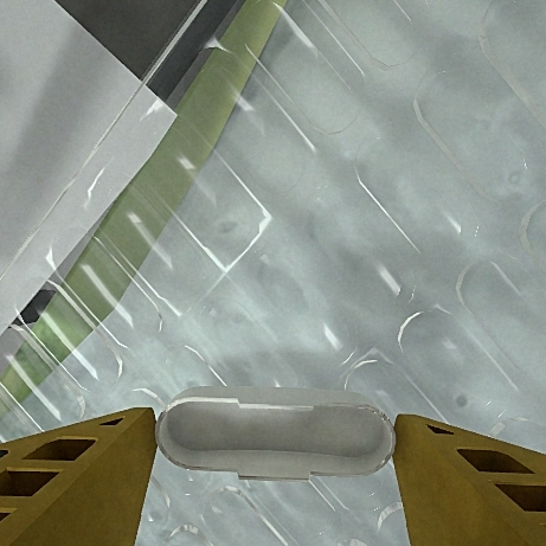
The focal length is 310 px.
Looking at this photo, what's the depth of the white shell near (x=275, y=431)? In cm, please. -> 9.0 cm
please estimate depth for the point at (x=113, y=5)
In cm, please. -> 63.9 cm
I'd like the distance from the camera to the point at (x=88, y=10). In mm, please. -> 639 mm
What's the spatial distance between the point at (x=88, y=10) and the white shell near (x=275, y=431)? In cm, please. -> 80.8 cm
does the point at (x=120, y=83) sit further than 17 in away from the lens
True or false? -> false
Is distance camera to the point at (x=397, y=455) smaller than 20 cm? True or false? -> true
